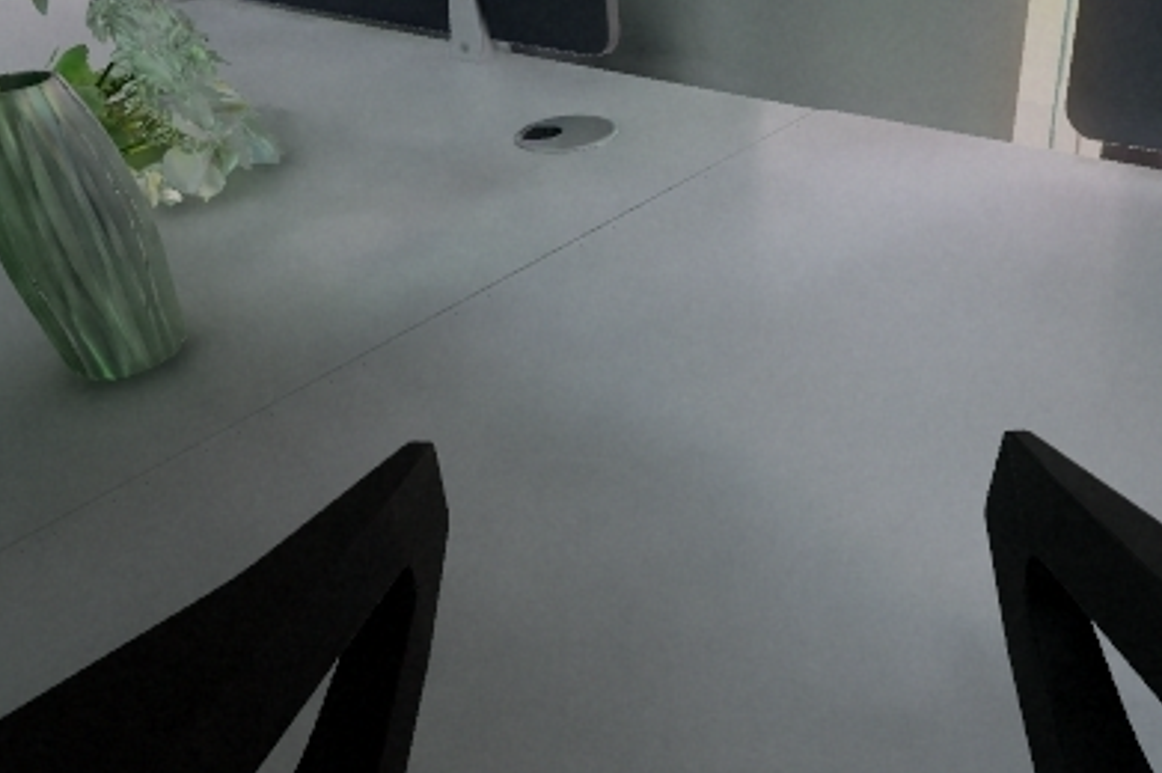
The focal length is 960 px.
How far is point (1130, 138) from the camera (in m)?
0.513
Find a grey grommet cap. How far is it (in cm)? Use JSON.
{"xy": [572, 129], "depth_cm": 64.7}
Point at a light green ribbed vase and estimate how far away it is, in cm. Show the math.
Position in the image: (108, 257)
Endpoints: (2, 74), (136, 374)
Span in pixels = √((136 - 2)² + (374 - 74)²) = 329 px
Physical span ≈ 12.8 cm
Distance = focal length · physical span / span in pixels = 960 · 12.8 / 329 = 37.3 cm
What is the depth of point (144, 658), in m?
0.069
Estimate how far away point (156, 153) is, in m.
0.599
